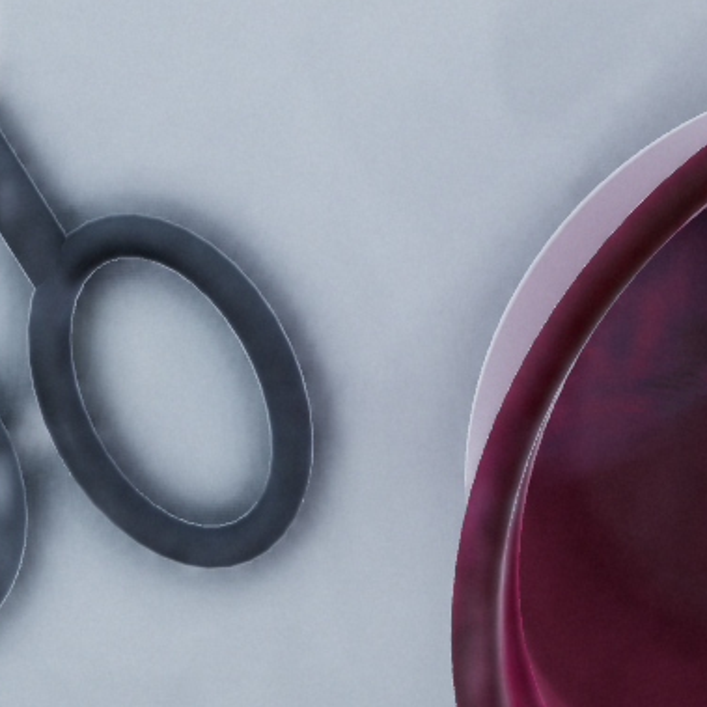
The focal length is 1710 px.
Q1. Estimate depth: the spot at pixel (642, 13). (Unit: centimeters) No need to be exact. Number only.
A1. 26

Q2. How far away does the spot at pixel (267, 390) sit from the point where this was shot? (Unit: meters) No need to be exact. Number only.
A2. 0.26

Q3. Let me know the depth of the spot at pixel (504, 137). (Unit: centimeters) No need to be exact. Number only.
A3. 26

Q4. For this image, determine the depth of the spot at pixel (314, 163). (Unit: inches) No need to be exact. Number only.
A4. 10

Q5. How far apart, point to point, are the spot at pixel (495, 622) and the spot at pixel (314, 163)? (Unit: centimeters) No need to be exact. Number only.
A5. 9

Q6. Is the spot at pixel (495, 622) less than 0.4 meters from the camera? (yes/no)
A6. Yes.

